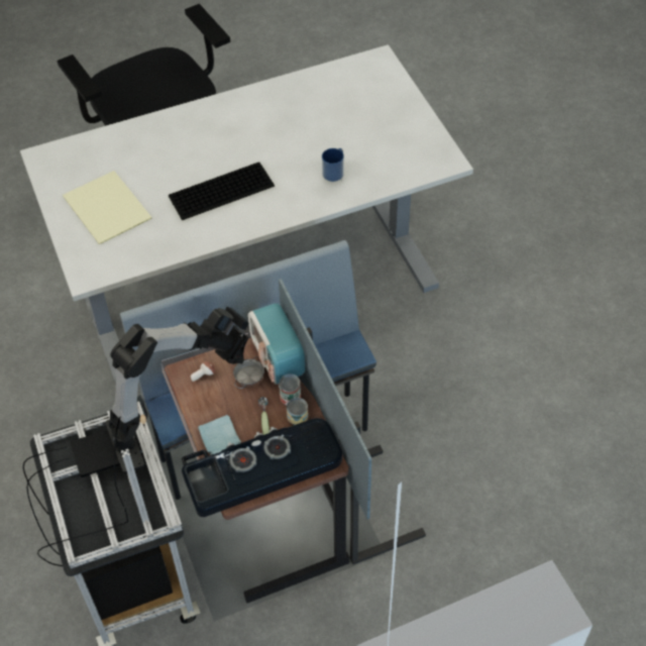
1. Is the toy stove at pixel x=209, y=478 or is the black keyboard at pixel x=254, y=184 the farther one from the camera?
The black keyboard.
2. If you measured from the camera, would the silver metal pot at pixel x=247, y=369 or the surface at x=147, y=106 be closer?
Closer: the silver metal pot at pixel x=247, y=369
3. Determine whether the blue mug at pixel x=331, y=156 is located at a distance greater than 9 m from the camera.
No.
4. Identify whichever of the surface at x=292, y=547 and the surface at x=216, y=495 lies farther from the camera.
It's the surface at x=292, y=547.
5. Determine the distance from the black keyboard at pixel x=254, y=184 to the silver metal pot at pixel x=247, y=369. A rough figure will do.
I get 0.8 m.
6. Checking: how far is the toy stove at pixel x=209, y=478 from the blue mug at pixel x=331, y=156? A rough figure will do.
My estimate is 1.3 m.
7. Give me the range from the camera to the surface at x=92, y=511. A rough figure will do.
Depth: 3.5 m.
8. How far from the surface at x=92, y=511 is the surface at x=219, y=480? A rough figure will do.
It's about 0.4 m.
